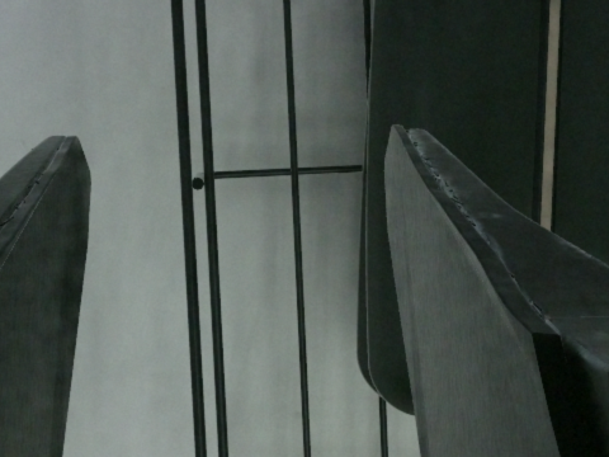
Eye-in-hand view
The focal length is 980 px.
[request] The black wire dish rack at 198,387 — depth? No need to be exact.
[reply] About 18 centimetres.
[request] Depth comparison between the spot at 496,429 and the spot at 132,52: which is farther?
[reply] The spot at 132,52 is deeper.
[request] How far is the spot at 447,117 from where the picture was taken? No need to be exact.
[reply] Around 29 centimetres.
[request] Estimate the distance between the camera and the spot at 185,316. No need to be exact.
[reply] The camera is 34 centimetres from the spot at 185,316.
